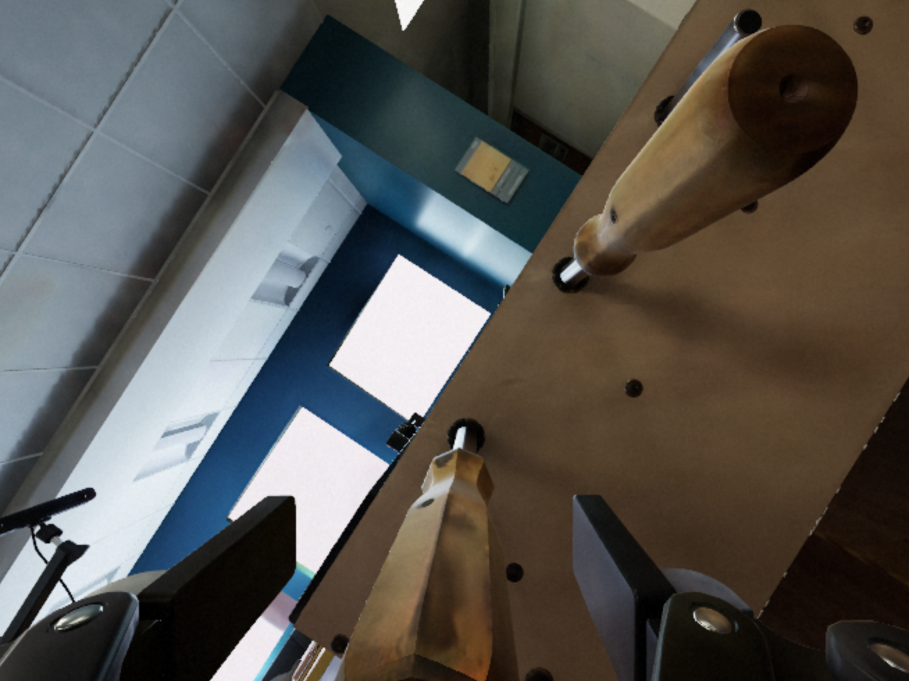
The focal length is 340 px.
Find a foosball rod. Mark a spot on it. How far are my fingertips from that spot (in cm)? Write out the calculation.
Where the fingertips would meet: pixel (438, 516), depth ≈ 10.1 cm
Foosball rod: pixel (737, 116), depth ≈ 7.5 cm
Forward = object depth - fingertip depth = 7.5 - 10.1 = -2.6 cm
Right of the fingertips ≈ 6.9 cm
Down from the fingertips ≈ -10.2 cm
Straight-line distance = sqrt(forward^2 + right^2 + down^2) = sqrt((-2.6)^2 + 6.9^2 + (-10.2)^2) = 12.6 cm
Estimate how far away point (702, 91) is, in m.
0.08
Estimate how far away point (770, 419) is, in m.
0.26
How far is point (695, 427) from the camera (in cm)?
26.1
